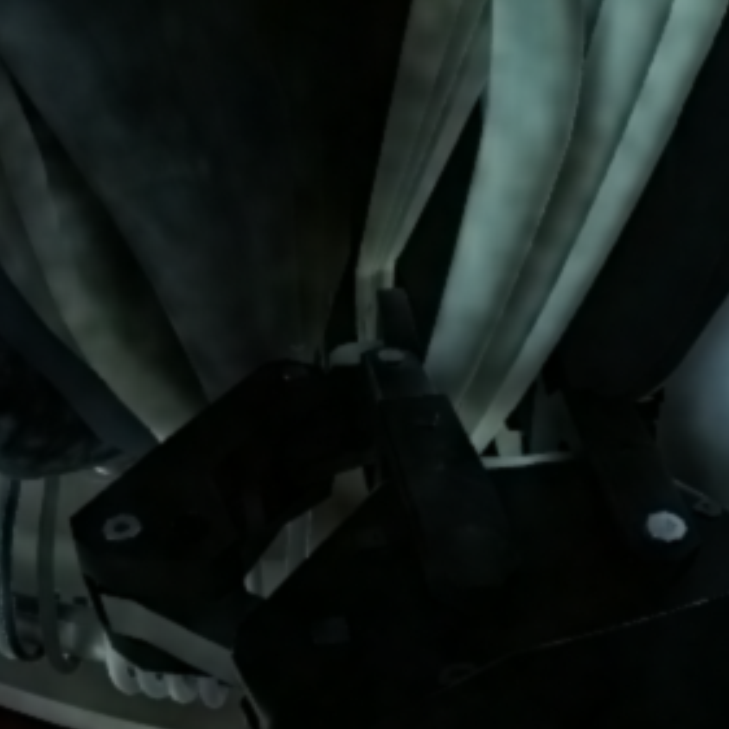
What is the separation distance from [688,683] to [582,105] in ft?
0.189

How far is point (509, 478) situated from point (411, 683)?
0.039 meters

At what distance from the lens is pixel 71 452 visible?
129mm

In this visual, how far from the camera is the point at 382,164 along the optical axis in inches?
8.24

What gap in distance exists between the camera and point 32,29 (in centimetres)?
6.1

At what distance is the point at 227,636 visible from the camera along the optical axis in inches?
3.05

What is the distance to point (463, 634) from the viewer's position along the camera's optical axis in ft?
0.235

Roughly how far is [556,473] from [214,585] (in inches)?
2.09

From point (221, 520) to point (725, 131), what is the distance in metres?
0.078

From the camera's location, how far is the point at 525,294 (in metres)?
0.098

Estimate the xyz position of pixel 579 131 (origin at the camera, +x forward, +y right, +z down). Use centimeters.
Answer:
(6.8, 2.5, -2.6)

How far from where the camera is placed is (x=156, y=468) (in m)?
0.096

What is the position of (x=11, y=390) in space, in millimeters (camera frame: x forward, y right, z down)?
(96, -58, 5)

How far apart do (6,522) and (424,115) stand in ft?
0.834

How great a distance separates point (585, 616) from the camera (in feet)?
0.237

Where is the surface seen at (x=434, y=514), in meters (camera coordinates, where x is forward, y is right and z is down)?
(0.080, 0.009, 0.019)

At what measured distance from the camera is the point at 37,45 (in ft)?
0.207
